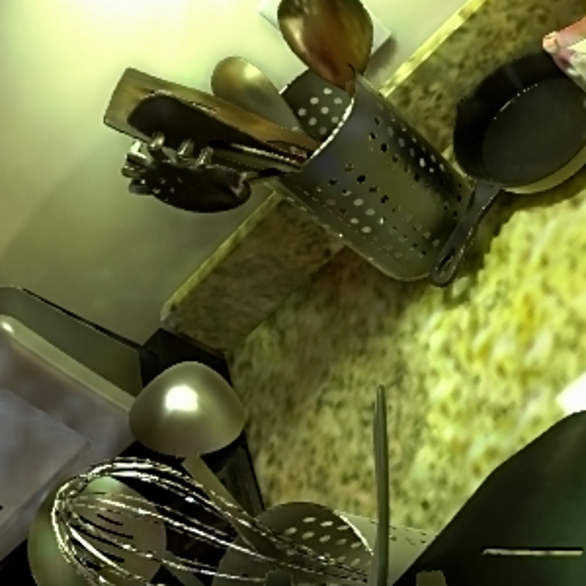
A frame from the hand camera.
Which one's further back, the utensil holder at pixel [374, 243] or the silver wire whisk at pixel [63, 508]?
the utensil holder
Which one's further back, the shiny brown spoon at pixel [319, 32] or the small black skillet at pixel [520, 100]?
the small black skillet
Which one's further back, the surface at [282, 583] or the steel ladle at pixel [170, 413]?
the steel ladle at pixel [170, 413]
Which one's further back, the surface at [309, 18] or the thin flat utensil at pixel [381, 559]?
the surface at [309, 18]
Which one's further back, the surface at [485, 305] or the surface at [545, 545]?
the surface at [485, 305]
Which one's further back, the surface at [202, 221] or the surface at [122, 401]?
the surface at [202, 221]
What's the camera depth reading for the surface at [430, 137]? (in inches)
about 23.7 inches
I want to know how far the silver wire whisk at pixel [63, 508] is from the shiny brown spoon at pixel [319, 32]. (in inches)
about 15.0 inches
